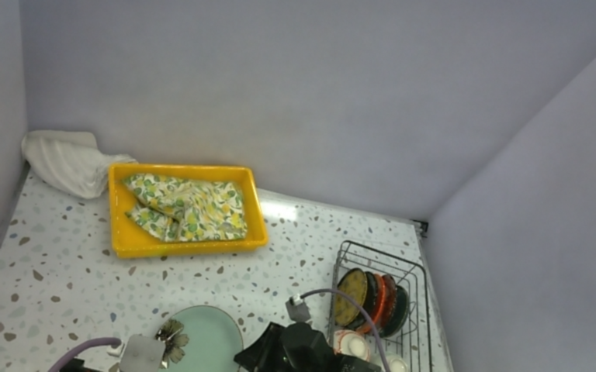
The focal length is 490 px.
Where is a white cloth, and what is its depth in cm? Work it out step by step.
Location: (49, 153)
Edges: (58, 189), (91, 133)
Apparent span = √((91 - 58)² + (189 - 133)²) = 65 px
Actual span ≈ 15.4 cm
Depth = focal length × actual span / apparent span = 490 × 15.4 / 65 = 116.1 cm
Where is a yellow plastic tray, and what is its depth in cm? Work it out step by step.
Location: (132, 239)
Edges: (110, 211), (259, 203)
Apparent span = √((259 - 110)² + (211 - 203)²) = 149 px
Actual span ≈ 37.5 cm
Depth = focal length × actual span / apparent span = 490 × 37.5 / 149 = 123.3 cm
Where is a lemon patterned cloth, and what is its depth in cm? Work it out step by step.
Location: (199, 210)
Edges: (133, 208), (244, 208)
Apparent span = 244 - 133 = 111 px
Actual span ≈ 28.2 cm
Depth = focal length × actual span / apparent span = 490 × 28.2 / 111 = 124.5 cm
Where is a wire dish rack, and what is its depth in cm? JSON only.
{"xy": [335, 284], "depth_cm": 117.8}
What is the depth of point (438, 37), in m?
1.03
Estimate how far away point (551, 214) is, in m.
1.13
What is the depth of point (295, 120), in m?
1.21
